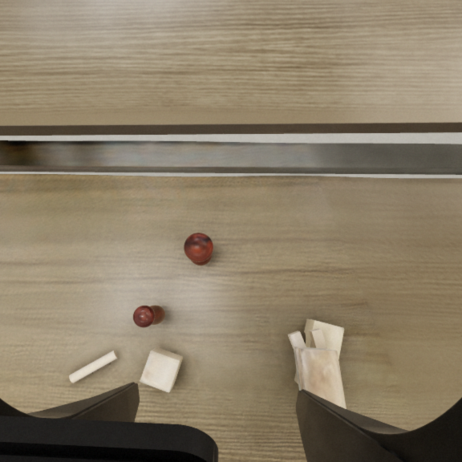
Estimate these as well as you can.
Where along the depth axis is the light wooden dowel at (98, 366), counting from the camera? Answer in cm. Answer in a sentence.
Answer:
In camera coordinates, the light wooden dowel at (98, 366) has a depth of 34.3 centimeters.
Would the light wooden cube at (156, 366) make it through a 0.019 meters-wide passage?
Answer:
No
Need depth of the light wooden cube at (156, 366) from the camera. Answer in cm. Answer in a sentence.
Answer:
The estimated depth of the light wooden cube at (156, 366) from the camera is 32.2 centimeters.
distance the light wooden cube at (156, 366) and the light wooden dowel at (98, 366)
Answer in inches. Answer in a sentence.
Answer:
The direct distance between the light wooden cube at (156, 366) and the light wooden dowel at (98, 366) works out to 2.5 inches.
